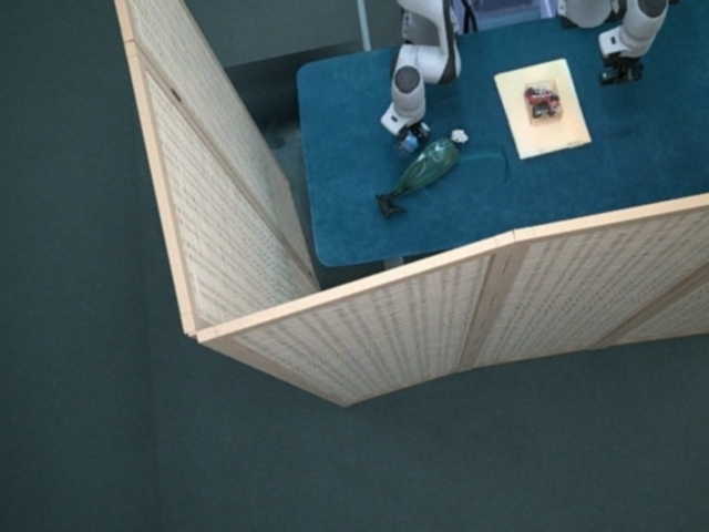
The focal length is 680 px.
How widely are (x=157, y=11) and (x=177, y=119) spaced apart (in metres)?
0.30

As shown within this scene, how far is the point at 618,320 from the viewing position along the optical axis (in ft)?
6.80

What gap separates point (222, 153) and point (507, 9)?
1283 millimetres

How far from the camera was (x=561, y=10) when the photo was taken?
2183mm

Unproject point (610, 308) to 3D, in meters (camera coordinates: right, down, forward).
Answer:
(0.686, 0.114, 1.829)

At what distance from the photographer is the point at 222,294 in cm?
128.8

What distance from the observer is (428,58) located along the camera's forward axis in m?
1.80

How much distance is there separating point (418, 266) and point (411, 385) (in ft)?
5.41

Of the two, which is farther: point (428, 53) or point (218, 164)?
point (428, 53)

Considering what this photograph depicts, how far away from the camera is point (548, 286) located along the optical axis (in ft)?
4.68

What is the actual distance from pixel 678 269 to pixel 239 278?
94.8 cm

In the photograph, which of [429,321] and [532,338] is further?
[532,338]

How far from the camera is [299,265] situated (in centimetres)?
242.2

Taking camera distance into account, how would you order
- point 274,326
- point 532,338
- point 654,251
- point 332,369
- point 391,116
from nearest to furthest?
point 274,326
point 654,251
point 332,369
point 391,116
point 532,338

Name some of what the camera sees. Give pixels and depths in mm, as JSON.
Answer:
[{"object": "folding screen", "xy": [286, 329], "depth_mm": 1177}, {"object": "clear box", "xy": [540, 99], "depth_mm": 2044}, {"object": "green bottle", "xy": [442, 157], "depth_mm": 2033}]

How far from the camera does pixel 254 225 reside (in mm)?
1832

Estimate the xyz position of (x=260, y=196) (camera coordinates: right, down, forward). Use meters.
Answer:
(-0.282, -0.209, 2.063)

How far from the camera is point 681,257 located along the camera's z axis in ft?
4.48
